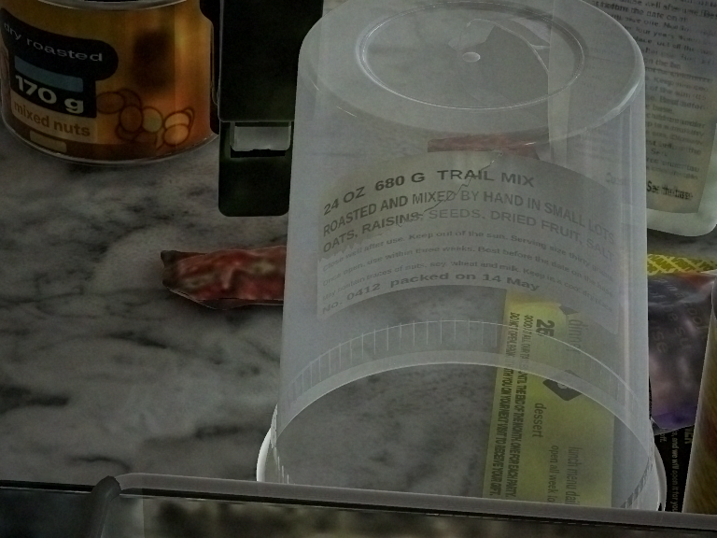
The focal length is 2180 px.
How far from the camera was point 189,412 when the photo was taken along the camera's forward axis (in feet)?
2.12

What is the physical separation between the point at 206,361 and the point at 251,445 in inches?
1.71

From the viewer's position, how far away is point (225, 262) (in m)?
0.69

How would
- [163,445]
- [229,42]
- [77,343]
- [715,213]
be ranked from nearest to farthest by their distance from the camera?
[229,42]
[163,445]
[77,343]
[715,213]

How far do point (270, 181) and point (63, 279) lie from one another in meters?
0.09

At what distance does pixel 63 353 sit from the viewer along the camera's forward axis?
2.191 feet

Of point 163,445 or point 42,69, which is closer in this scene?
point 163,445

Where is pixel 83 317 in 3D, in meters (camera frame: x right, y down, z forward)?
(-0.086, 0.015, 0.684)

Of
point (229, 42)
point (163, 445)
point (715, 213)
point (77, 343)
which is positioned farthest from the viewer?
point (715, 213)

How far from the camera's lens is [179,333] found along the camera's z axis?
0.68m

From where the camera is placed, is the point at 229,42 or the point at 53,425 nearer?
the point at 229,42

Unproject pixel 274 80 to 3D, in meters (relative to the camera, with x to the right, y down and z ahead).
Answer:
(-0.023, -0.052, 0.601)

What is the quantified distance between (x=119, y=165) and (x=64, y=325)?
9.6cm

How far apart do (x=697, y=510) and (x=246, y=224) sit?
26.2 cm

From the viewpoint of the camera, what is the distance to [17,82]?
758 mm

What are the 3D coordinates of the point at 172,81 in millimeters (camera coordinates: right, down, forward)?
(-64, -64, 749)

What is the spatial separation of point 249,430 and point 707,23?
0.19 metres

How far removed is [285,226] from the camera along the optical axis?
73.2 cm

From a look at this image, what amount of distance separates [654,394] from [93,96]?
0.762ft

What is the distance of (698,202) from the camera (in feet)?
2.37

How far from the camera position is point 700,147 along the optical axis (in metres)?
0.71

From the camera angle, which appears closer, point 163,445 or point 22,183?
point 163,445

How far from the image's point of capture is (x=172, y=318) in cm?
68.6
